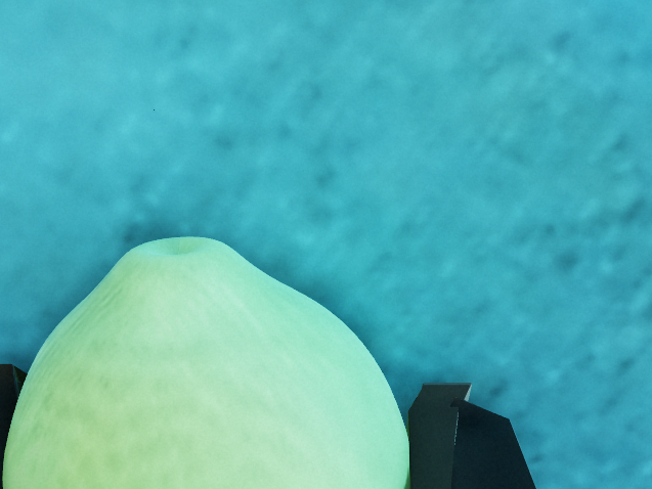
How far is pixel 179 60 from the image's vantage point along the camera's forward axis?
0.126 m

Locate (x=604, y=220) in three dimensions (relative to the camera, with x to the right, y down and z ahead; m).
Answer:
(0.032, -0.003, 0.131)

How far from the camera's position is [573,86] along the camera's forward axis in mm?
126

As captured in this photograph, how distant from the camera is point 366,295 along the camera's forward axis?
13.5cm

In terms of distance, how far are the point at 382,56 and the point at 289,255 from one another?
0.025 metres

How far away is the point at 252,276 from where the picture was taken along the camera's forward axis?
11.1 cm

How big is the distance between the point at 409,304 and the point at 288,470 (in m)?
0.038

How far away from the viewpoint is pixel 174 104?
0.127 meters

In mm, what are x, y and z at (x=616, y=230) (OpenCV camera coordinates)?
(33, -2, 132)

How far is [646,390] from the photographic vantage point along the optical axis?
13.9cm

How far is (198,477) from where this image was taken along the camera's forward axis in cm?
9.9

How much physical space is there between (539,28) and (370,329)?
40 millimetres

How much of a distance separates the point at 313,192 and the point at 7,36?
38 millimetres

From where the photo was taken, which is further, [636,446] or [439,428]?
[636,446]

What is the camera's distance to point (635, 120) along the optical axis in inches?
5.02

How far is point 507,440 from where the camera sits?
0.117 meters

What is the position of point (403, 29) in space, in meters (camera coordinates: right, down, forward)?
(0.008, -0.023, 0.124)

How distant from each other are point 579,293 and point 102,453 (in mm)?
61
